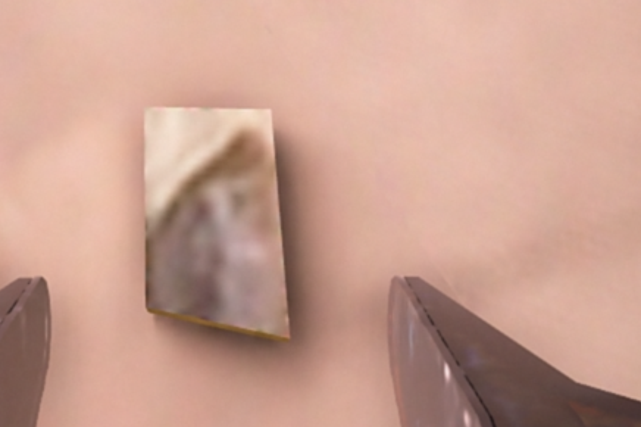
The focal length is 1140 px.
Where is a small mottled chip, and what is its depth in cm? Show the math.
Location: (209, 268)
Endpoints: (215, 109), (217, 326)
Apparent size = sqrt((217 - 215)^2 + (326 - 109)^2) = 217 px
Physical size ≈ 2.2 cm
Depth = focal length * physical size / apparent size = 1140 * 2.2 / 217 = 11.6 cm
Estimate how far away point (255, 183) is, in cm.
11.6
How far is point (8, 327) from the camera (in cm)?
7.9
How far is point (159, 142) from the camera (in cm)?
11.7
